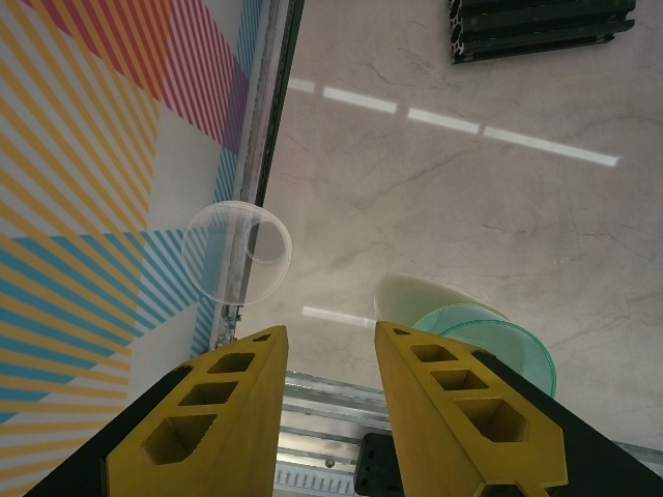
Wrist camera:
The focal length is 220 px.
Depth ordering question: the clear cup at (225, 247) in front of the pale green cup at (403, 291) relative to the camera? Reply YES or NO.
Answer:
NO.
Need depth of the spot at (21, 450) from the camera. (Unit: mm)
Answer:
112 mm.
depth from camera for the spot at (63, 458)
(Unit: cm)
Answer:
13.6 cm.
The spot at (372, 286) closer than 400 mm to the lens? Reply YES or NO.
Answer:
YES.
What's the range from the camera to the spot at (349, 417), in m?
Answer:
0.278 m.
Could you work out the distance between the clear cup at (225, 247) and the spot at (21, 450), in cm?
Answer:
15.0 cm.
